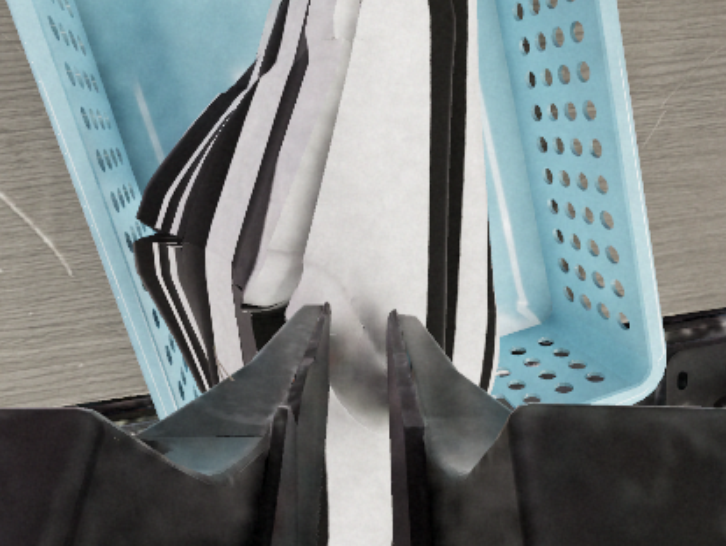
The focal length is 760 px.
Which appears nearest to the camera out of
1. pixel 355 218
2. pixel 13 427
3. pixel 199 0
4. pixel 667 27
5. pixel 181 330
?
pixel 13 427

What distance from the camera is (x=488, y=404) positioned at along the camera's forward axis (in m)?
0.095

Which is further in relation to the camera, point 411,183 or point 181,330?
point 181,330

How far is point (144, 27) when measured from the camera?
33.7cm

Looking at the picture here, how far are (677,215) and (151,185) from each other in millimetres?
291

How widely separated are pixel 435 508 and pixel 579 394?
273 millimetres

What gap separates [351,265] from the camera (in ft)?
0.516

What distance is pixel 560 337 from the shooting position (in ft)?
1.254

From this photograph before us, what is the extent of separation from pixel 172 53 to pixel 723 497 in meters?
0.339

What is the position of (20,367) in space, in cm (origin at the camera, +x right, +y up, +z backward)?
(-16.1, -4.5, -35.2)

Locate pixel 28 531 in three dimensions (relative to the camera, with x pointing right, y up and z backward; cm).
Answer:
(-1.4, -1.1, -3.0)

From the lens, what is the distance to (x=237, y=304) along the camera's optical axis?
17.0 centimetres

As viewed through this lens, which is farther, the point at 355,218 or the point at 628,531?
the point at 355,218

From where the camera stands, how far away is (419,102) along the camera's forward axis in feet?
0.576

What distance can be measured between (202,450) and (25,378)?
12.46 inches

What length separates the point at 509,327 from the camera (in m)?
0.399

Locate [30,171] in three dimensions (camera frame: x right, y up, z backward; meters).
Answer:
(-0.148, 0.045, -0.339)

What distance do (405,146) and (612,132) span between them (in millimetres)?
163

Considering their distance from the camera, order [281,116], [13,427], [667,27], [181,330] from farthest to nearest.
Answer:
[667,27] → [181,330] → [281,116] → [13,427]

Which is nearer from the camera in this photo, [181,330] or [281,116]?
[281,116]

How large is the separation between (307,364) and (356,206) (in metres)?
0.063

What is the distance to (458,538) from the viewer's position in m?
0.056

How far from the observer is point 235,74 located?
0.347 m
